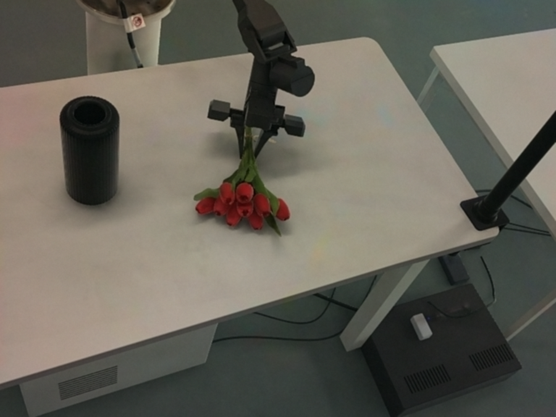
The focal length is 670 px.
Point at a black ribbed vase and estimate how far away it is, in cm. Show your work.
Location: (93, 168)
Opposite edges: (62, 150), (119, 150)
Size in the image = 119 − 62 = 57 px
Real size ≈ 9.2 cm
Depth = focal length × real size / size in the image = 670 × 9.2 / 57 = 108.1 cm
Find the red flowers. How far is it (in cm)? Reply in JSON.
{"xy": [247, 181], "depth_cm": 120.2}
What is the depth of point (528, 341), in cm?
212.4
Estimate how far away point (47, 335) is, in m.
1.049
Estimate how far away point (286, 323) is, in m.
1.981
